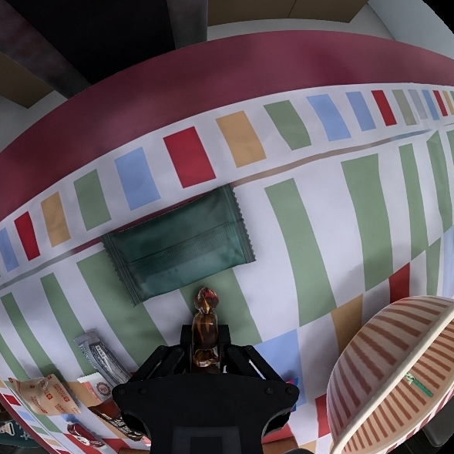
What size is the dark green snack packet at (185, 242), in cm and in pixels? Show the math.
Real size ≈ 8.9 cm
Edges: (114, 270), (243, 221)
Apparent size = √((243 − 114)² + (270 − 221)²) = 138 px
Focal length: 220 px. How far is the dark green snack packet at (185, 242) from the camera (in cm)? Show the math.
Distance = focal length × real size / apparent size = 220 × 8.9 / 138 = 14.2 cm
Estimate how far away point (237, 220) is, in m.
0.14
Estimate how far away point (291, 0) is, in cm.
57.7
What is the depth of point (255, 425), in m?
0.07
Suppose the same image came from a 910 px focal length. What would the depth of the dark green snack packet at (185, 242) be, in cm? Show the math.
Distance = focal length × real size / apparent size = 910 × 8.9 / 138 = 58.7 cm
